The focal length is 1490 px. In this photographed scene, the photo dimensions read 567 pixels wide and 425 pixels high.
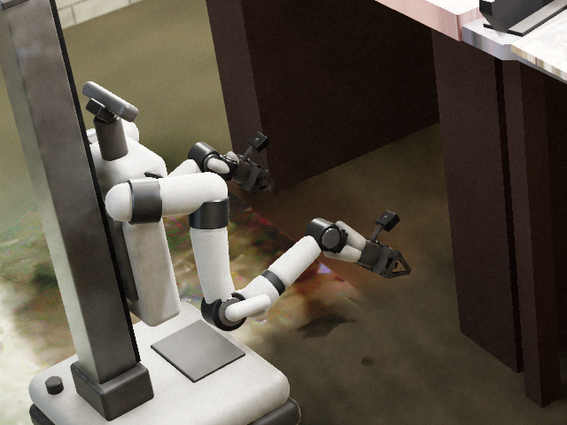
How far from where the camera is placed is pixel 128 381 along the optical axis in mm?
3379

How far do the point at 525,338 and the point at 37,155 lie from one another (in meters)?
1.21

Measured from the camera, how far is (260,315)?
326.2 centimetres

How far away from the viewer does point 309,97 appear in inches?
176.37

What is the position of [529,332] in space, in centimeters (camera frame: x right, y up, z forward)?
(56.7, -27.7, 344.7)

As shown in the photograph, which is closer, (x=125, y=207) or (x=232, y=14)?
(x=125, y=207)

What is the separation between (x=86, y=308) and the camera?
3.27m

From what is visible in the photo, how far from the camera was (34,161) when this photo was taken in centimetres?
311.3

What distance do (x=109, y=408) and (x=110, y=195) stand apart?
552 mm

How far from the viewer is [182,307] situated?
3740 mm

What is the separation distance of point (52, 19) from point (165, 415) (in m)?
0.96

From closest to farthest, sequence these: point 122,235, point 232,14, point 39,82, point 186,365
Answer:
point 39,82 → point 122,235 → point 186,365 → point 232,14

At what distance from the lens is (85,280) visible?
3.24m

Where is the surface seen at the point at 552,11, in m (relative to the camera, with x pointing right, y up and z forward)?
(0.545, 0.407, 3.030)

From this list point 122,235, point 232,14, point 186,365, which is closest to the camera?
point 122,235

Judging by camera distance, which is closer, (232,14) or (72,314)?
(72,314)

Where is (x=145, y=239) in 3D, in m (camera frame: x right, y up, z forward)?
(-0.300, -0.059, 3.253)

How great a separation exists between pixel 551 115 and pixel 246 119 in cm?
134.3

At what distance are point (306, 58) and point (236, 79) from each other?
21.9cm

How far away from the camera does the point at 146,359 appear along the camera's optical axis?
3576mm

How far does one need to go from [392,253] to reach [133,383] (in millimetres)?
656

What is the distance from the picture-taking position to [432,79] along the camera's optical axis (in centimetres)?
470.6

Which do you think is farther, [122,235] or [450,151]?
[450,151]
